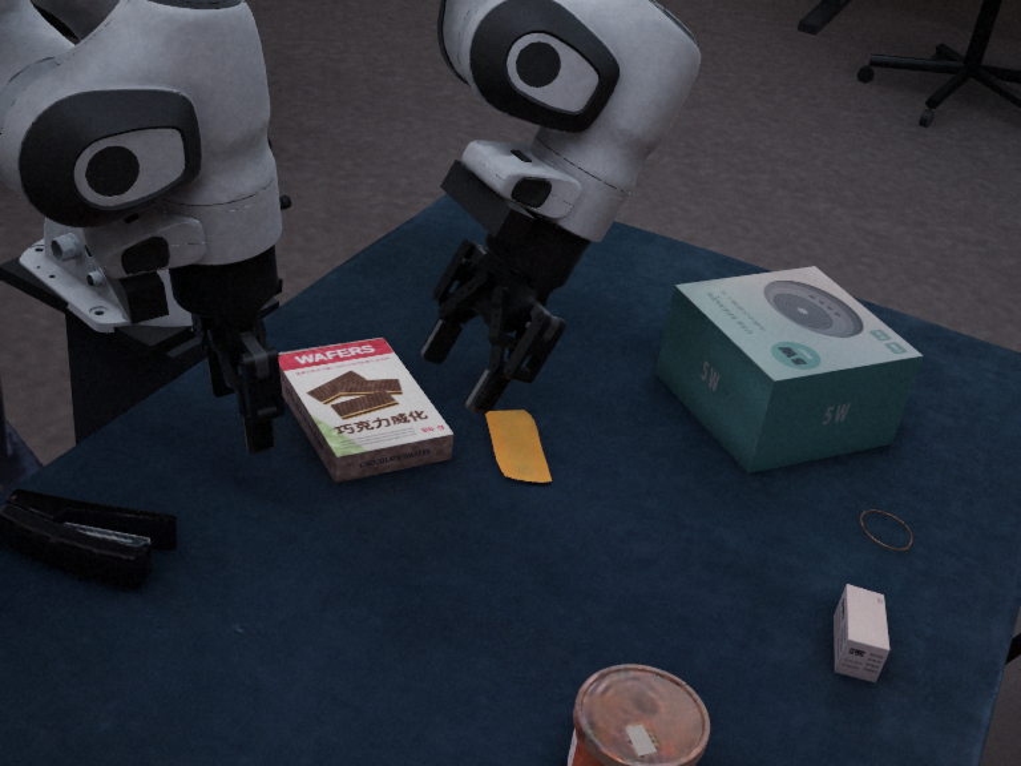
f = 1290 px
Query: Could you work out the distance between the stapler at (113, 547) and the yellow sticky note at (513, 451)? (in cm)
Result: 34.2 cm
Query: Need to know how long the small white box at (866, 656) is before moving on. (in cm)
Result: 6.8 cm
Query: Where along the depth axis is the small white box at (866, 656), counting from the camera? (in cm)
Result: 90.2 cm
